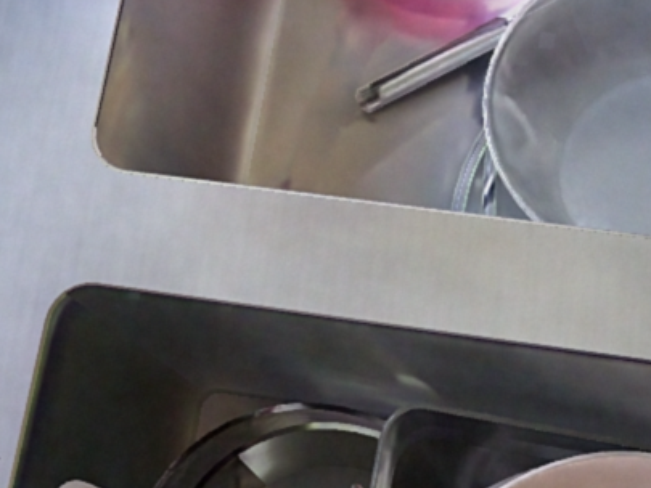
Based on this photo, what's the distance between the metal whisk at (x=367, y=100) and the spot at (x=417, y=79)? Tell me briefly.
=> Around 4.1 centimeters.
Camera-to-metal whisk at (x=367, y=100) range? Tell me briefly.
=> Maybe 91.0 centimeters.
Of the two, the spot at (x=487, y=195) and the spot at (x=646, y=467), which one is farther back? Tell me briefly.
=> That's the spot at (x=487, y=195).
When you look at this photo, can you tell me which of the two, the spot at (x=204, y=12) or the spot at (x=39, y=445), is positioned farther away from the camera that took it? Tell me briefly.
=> The spot at (x=204, y=12), by depth.
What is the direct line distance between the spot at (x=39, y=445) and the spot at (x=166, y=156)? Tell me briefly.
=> Just about 20.8 centimeters.
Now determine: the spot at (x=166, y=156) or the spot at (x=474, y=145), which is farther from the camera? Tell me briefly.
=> Probably the spot at (x=474, y=145).
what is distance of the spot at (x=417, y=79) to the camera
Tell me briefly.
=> 91.0 centimeters, roughly.
